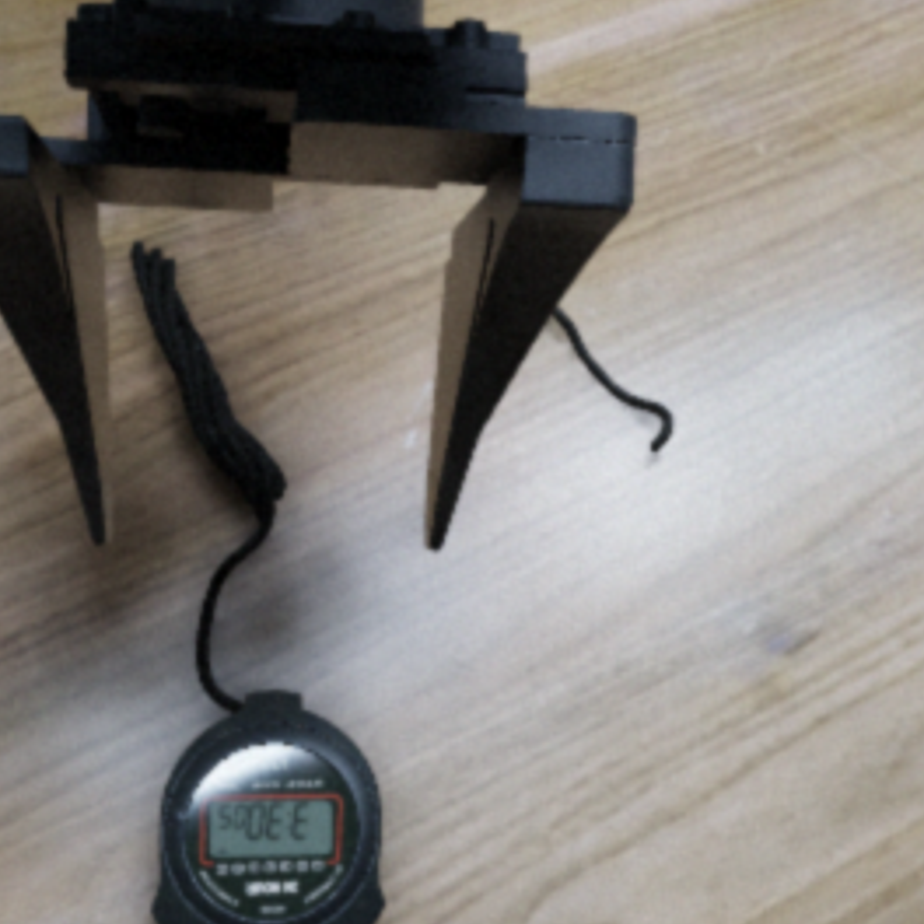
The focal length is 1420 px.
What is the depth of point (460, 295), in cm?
31.2
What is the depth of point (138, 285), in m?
0.435
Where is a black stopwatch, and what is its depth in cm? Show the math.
Pixel: (239, 894)
Edge pixels: (157, 829), (380, 829)
Span in the image = 380 - 157 = 223 px
Physical span ≈ 5.8 cm
Distance from the camera = focal length × physical span / span in the image = 1420 × 5.8 / 223 = 36.9 cm
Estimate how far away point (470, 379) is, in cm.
30.0
